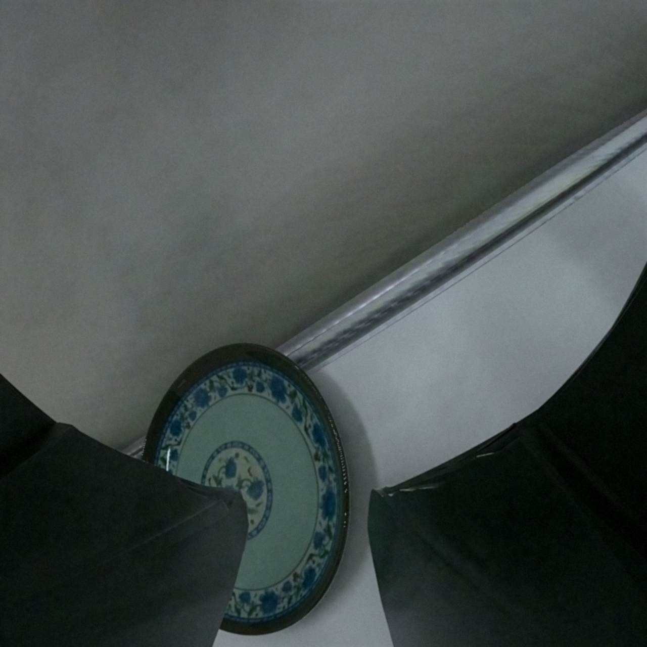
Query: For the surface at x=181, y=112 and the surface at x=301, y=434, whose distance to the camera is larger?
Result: The surface at x=301, y=434
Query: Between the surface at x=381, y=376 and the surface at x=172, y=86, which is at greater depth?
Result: The surface at x=381, y=376
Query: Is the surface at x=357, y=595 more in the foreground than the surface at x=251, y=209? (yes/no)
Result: Yes
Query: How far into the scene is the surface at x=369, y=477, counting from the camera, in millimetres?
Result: 125 mm
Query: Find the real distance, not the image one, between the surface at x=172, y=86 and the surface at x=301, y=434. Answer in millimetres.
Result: 153 mm
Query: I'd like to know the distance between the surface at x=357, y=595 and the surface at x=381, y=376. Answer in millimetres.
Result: 96 mm
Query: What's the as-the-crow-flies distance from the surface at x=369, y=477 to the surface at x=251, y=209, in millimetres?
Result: 130 mm
